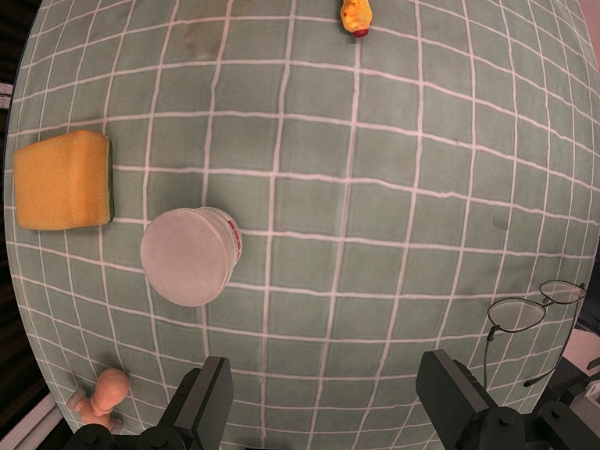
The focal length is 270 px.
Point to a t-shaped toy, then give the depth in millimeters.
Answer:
(105, 394), 170 millimeters

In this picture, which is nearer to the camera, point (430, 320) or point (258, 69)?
point (258, 69)

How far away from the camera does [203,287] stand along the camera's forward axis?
13.4cm

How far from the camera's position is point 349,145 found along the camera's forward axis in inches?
6.65

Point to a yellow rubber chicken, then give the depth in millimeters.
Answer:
(351, 20), 143 millimeters

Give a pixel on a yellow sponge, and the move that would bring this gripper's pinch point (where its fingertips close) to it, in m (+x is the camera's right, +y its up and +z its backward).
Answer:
(66, 183), offset (-0.170, 0.085, -0.043)

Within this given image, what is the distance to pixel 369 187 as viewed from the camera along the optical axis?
0.174 m

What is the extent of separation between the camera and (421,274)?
0.605ft

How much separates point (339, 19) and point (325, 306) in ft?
0.683

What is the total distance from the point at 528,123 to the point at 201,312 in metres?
0.314

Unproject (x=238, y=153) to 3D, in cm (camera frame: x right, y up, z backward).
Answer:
(-4.0, 4.7, -17.0)

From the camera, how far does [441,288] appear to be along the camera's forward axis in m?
0.186

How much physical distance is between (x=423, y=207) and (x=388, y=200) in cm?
2.7

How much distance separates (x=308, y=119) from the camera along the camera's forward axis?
167mm

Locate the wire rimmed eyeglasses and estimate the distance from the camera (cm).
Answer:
(508,312), 16.4 cm

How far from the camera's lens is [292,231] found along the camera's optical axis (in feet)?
0.588

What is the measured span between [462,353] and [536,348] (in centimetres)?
12.1

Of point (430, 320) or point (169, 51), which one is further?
point (430, 320)

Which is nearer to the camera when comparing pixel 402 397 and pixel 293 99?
pixel 293 99

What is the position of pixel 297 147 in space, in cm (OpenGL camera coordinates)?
(-0.2, 5.0, -17.0)

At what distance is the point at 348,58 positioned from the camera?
0.159 m
